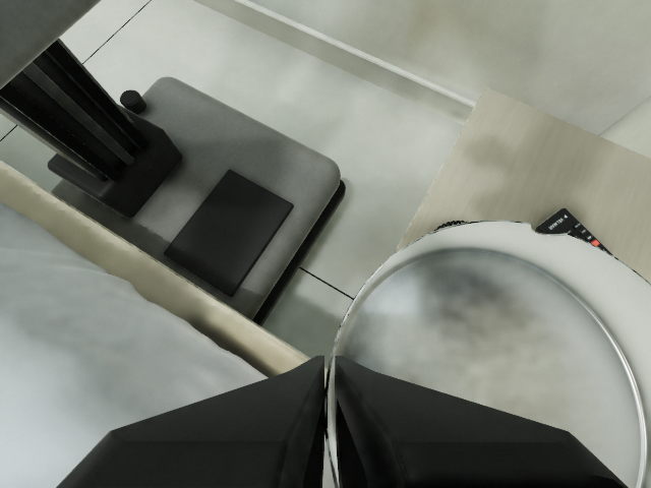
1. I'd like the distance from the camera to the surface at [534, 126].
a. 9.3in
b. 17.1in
b
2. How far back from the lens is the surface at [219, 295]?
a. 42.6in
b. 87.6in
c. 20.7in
c
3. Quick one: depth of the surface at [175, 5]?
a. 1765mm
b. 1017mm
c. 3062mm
b
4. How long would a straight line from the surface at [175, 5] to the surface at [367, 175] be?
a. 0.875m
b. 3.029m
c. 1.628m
a
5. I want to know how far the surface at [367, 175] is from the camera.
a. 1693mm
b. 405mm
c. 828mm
c
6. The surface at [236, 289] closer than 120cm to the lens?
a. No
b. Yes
b
